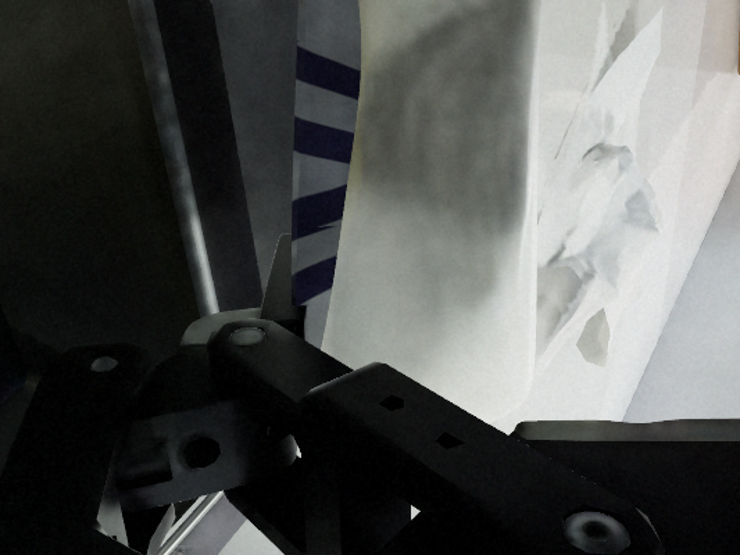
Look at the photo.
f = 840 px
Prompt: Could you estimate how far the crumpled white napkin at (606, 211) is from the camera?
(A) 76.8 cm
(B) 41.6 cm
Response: B

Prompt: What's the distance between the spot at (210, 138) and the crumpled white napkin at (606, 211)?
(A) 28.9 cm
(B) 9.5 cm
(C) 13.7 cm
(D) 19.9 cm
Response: A

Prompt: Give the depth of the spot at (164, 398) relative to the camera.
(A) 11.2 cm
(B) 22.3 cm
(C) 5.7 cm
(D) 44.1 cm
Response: A

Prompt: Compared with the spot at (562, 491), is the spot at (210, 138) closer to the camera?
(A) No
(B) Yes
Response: A

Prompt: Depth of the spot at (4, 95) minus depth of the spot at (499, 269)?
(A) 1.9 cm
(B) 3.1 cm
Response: B

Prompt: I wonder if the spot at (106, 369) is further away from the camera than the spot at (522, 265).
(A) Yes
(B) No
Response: B

